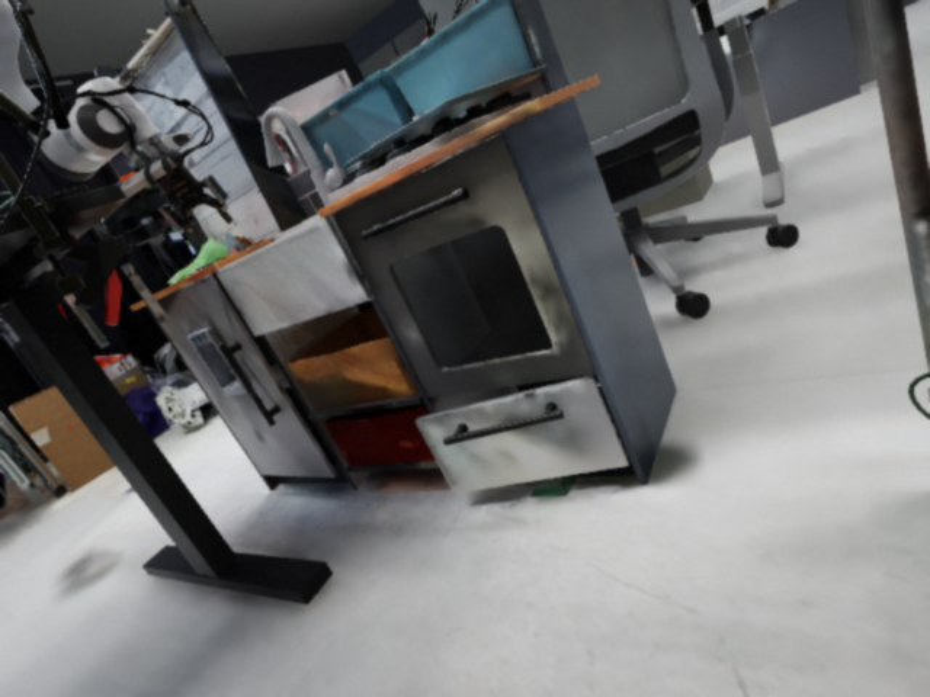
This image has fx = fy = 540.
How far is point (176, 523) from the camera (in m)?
1.020
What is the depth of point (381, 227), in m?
0.796
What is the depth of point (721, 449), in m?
0.834
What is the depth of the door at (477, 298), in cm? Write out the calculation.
Actual span ~ 35.0 cm
Edge pixels: (418, 174), (519, 384)
Apparent span = sqrt((519 - 418)**2 + (384 - 174)**2) = 233 px
Depth = focal length * actual span / apparent span = 540 * 35.0 / 233 = 81.1 cm
